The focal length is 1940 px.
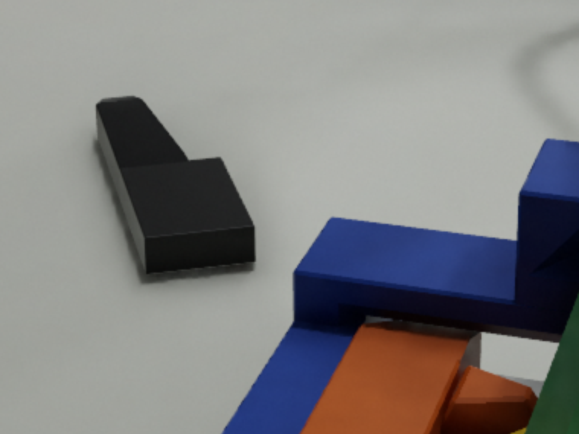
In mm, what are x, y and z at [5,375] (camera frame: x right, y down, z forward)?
(-37, 21, 251)

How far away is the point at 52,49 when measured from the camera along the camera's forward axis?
1.173 feet

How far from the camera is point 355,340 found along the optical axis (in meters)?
0.170

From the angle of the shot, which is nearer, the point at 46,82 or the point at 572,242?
the point at 572,242

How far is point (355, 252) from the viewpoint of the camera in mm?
177

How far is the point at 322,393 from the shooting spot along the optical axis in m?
0.163

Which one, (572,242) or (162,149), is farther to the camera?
(162,149)

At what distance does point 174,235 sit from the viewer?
273 millimetres

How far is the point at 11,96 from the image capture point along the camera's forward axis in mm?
337

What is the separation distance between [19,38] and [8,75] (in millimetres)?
19

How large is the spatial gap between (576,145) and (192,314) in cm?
10.3

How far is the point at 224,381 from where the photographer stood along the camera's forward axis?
0.817ft

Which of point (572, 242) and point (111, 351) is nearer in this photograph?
point (572, 242)

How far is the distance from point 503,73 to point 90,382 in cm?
12.3

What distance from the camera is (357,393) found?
162 mm

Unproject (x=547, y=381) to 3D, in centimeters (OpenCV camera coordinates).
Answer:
(1.9, 1.2, 14.5)

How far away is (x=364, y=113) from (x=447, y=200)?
0.036 metres
